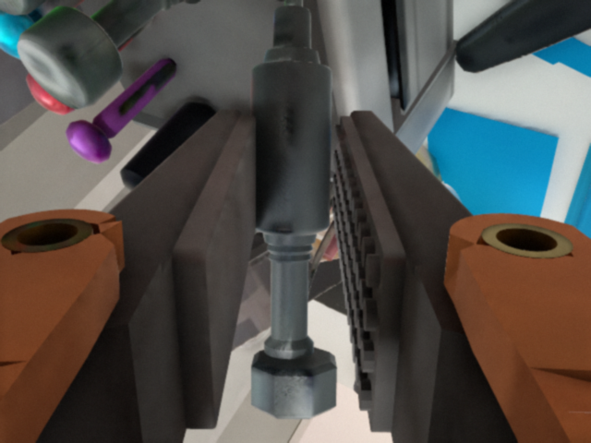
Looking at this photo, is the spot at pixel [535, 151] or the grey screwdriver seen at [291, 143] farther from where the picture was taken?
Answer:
spot at pixel [535, 151]
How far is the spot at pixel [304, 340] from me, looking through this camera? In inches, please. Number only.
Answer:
4.4
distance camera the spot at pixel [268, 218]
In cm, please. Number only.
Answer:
10.5
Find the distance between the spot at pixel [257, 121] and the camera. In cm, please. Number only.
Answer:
10.5
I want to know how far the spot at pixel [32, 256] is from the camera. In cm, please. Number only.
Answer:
3.7
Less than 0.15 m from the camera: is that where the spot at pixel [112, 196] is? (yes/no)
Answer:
no
